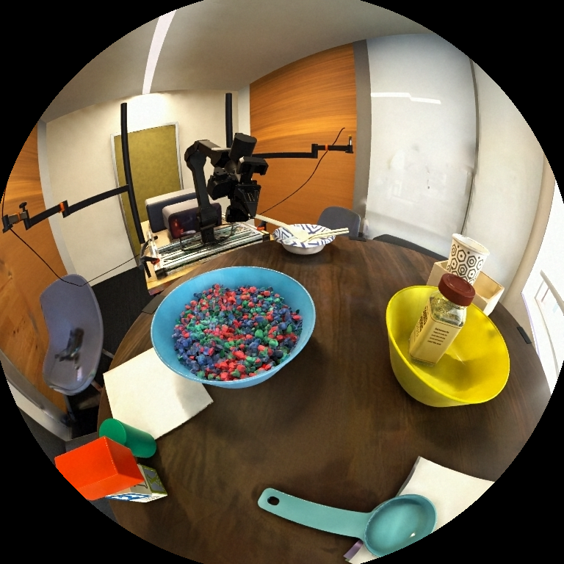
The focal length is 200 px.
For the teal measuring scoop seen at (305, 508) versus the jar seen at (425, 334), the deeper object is the jar.
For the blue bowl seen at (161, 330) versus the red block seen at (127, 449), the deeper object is the blue bowl.
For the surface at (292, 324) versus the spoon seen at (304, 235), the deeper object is the spoon seen at (304, 235).
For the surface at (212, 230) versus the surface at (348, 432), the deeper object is the surface at (212, 230).
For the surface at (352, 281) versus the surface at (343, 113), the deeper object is the surface at (343, 113).
